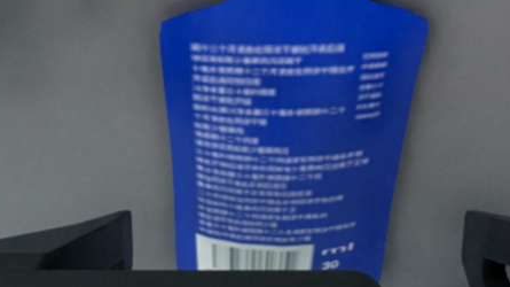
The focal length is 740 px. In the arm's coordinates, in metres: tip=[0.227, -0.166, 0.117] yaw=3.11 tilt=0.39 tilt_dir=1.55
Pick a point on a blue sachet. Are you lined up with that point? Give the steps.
Blue sachet: at (290, 94)
Where the gripper would land: (292, 181)
Gap right in the image ≈ -0.002 m
Gap up in the image ≈ 0.030 m
Image right, in the arm's axes = (cos(yaw), sin(yaw)) = (cos(3.11), sin(3.11)) = (-1.000, 0.032)
Image up, in the arm's axes = (-sin(yaw), cos(yaw)) = (-0.032, -1.000)
Move = gap right · image right + gap up · image up = -0.002 · (-1.000, 0.032) + 0.030 · (-0.032, -1.000) = (0.001, -0.030) m
Target = tip + move = (0.227, -0.166) + (0.001, -0.030) = (0.228, -0.196) m
Distance to move = √(0.001² + (-0.030)²) = 0.030 m
Lined up (within 0.02 m)? 0.030 ≥ 0.02, so no
